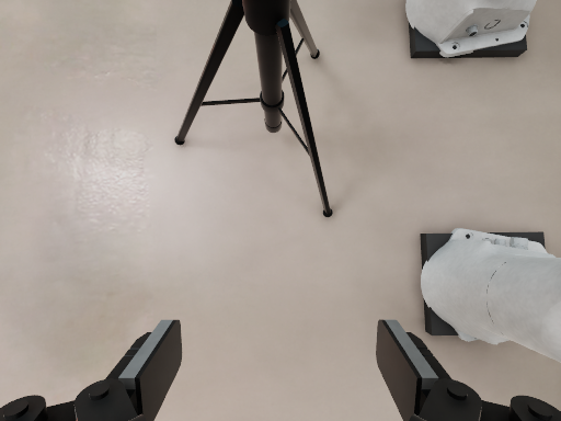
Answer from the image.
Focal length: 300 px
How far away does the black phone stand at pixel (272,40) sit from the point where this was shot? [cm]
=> It's roughly 26.4 centimetres from the lens.
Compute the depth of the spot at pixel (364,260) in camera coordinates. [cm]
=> 53.6 centimetres.
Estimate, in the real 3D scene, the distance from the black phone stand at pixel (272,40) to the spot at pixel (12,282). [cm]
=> Around 60.6 centimetres.
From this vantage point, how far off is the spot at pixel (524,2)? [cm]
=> I'd say 48.1 centimetres.
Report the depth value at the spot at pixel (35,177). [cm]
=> It's roughly 54.8 centimetres from the lens.
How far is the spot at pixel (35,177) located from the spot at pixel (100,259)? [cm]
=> They're about 19.5 centimetres apart.
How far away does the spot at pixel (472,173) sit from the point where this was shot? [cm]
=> That's 55.0 centimetres.
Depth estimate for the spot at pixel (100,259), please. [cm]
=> That's 53.5 centimetres.
